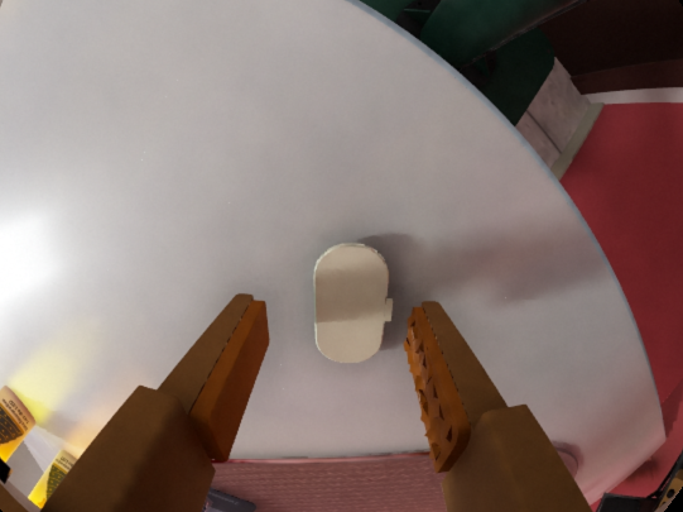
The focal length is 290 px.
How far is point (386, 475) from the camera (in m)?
0.102
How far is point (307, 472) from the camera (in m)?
0.103
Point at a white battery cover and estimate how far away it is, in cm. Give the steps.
Position in the image: (347, 302)
Edge pixels: (314, 303), (392, 301)
Span in the image = sqrt((392 - 314)^2 + (303 - 301)^2) = 78 px
Physical span: about 1.9 cm
Depth = focal length * physical span / span in the image = 290 * 1.9 / 78 = 7.1 cm
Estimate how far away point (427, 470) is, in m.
0.101
